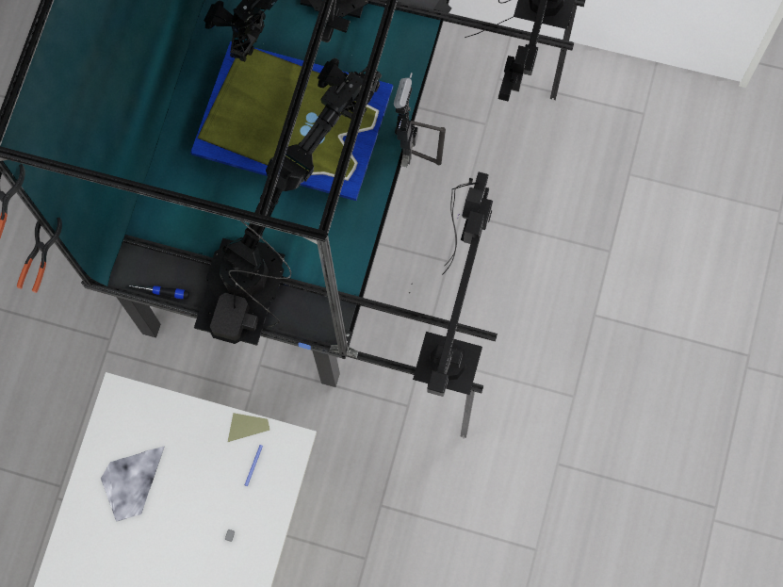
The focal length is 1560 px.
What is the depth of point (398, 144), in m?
4.482
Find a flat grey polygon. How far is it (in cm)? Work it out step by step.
Pixel: (130, 471)
Endpoints: (130, 456), (145, 503)
Apparent size = √((145 - 130)² + (503 - 456)²) = 49 px
Actual size ≈ 13.5 cm
Distance from the camera = focal length × actual size / apparent size = 1560 × 13.5 / 49 = 429.8 cm
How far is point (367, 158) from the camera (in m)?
4.405
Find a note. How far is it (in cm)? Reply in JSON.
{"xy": [237, 427], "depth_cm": 428.9}
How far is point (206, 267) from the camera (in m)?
4.417
